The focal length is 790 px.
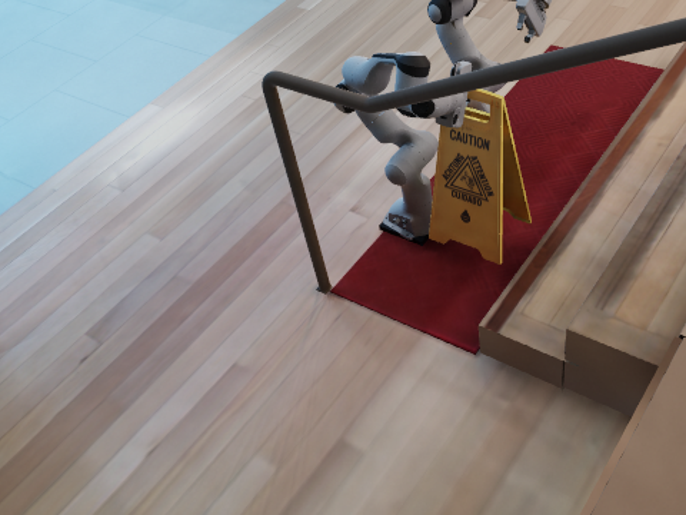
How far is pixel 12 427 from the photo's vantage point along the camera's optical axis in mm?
2766

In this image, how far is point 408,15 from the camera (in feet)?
14.096

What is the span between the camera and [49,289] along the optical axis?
3223 millimetres

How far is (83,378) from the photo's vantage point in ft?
9.399

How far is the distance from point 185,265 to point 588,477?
68.26 inches

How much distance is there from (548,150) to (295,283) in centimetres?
121.5

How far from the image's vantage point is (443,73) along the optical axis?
384.5 cm

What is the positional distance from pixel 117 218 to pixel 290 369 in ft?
3.994

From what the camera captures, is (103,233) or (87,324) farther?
(103,233)

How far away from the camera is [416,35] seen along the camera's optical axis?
4.137 meters

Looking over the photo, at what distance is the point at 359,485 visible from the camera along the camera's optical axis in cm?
238.0

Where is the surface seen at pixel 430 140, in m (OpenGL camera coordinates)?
(0.317, 0.420, -2.850)

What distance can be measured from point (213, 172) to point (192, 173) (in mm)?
101

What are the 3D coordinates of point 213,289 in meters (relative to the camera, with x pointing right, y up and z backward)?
(-0.495, -0.123, -3.068)

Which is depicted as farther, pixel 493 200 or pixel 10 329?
pixel 10 329

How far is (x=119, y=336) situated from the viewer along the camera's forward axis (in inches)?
117.21

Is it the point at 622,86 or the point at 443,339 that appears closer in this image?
the point at 443,339

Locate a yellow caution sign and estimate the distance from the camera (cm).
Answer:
[476, 152], 257.4 cm
